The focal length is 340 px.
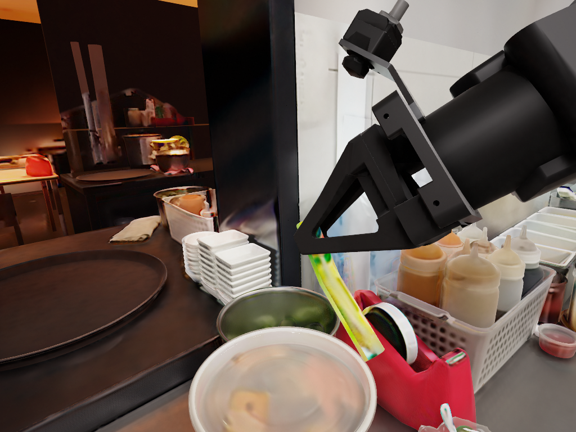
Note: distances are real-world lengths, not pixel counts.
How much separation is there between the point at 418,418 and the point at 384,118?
1.256 feet

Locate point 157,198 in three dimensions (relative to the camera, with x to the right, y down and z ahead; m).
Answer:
(-0.382, -0.052, 1.006)

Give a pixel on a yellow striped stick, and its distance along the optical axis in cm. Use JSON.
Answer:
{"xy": [364, 341], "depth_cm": 20.4}

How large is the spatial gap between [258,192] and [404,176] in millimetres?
390

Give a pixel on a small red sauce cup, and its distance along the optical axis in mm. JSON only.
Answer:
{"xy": [551, 338], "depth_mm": 527}

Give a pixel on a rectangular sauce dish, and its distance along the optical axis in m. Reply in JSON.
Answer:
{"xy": [229, 236], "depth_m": 0.651}

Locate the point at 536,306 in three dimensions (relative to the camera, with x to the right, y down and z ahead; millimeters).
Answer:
(378, 138, 523)

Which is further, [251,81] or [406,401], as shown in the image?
[251,81]

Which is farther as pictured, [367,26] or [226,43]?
[226,43]

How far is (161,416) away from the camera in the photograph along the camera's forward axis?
0.432 meters

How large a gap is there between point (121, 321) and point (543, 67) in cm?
57.9

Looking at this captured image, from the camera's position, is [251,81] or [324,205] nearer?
[324,205]

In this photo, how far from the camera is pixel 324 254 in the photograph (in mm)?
222

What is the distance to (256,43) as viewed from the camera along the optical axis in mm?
502

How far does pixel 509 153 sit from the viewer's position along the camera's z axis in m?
0.152

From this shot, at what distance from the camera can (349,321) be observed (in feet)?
0.685

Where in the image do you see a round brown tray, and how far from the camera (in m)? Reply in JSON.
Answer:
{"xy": [41, 306], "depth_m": 0.603}

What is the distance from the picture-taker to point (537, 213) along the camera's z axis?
92.9 cm

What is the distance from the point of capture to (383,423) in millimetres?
413

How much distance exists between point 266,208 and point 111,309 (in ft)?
1.040

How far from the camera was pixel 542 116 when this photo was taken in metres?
0.144
